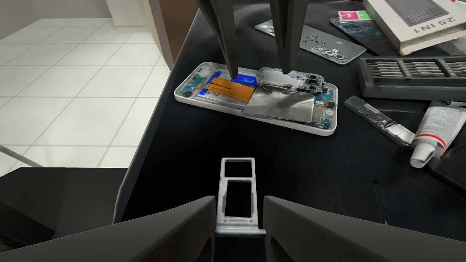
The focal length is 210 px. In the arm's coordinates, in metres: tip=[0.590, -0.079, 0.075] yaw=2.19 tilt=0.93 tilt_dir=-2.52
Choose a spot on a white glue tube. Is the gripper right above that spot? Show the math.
White glue tube: pixel (441, 128)
Spot straight below the gripper: (238, 255)
Error right in the picture ≈ 0.161 m
Error up in the picture ≈ 0.083 m
Picture right, in the arm's axes = (cos(yaw), sin(yaw)) = (cos(2.19), sin(2.19)) = (-0.580, 0.814)
Picture up, in the arm's axes = (-sin(yaw), cos(yaw)) = (-0.814, -0.580)
Move = error right × picture right + error up × picture up = 0.161 × (-0.580, 0.814) + 0.083 × (-0.814, -0.580) = (-0.161, 0.083) m
Goal = tip + move = (0.590, -0.079) + (-0.161, 0.083) = (0.429, 0.004) m
Distance to move = √((-0.161)² + 0.083²) = 0.181 m
Lined up (within 0.02 m)? 0.181 ≥ 0.02, so no
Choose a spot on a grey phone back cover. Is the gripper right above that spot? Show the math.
Grey phone back cover: pixel (339, 47)
Spot straight below the gripper: (238, 255)
Error right in the picture ≈ 0.149 m
Error up in the picture ≈ 0.257 m
Picture right, in the arm's axes = (cos(yaw), sin(yaw)) = (cos(2.19), sin(2.19)) = (-0.580, 0.814)
Picture up, in the arm's axes = (-sin(yaw), cos(yaw)) = (-0.814, -0.580)
Move = error right × picture right + error up × picture up = 0.149 × (-0.580, 0.814) + 0.257 × (-0.814, -0.580) = (-0.296, -0.028) m
Goal = tip + move = (0.590, -0.079) + (-0.296, -0.028) = (0.294, -0.107) m
Distance to move = √((-0.296)² + (-0.028)²) = 0.297 m
Lined up (within 0.02 m)? 0.297 ≥ 0.02, so no
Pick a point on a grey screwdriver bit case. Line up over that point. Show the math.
Grey screwdriver bit case: pixel (450, 81)
Spot straight below the gripper: (238, 255)
Error right in the picture ≈ 0.204 m
Error up in the picture ≈ 0.138 m
Picture right, in the arm's axes = (cos(yaw), sin(yaw)) = (cos(2.19), sin(2.19)) = (-0.580, 0.814)
Picture up, in the arm's axes = (-sin(yaw), cos(yaw)) = (-0.814, -0.580)
Move = error right × picture right + error up × picture up = 0.204 × (-0.580, 0.814) + 0.138 × (-0.814, -0.580) = (-0.231, 0.086) m
Goal = tip + move = (0.590, -0.079) + (-0.231, 0.086) = (0.359, 0.007) m
Distance to move = √((-0.231)² + 0.086²) = 0.246 m
Lined up to begin with (within 0.02 m)? 0.246 ≥ 0.02, so no
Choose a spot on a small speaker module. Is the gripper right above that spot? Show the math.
Small speaker module: pixel (374, 116)
Spot straight below the gripper: (238, 255)
Error right in the picture ≈ 0.129 m
Error up in the picture ≈ 0.113 m
Picture right, in the arm's axes = (cos(yaw), sin(yaw)) = (cos(2.19), sin(2.19)) = (-0.580, 0.814)
Picture up, in the arm's axes = (-sin(yaw), cos(yaw)) = (-0.814, -0.580)
Move = error right × picture right + error up × picture up = 0.129 × (-0.580, 0.814) + 0.113 × (-0.814, -0.580) = (-0.167, 0.039) m
Goal = tip + move = (0.590, -0.079) + (-0.167, 0.039) = (0.423, -0.040) m
Distance to move = √((-0.167)² + 0.039²) = 0.171 m
Lined up (within 0.02 m)? 0.171 ≥ 0.02, so no
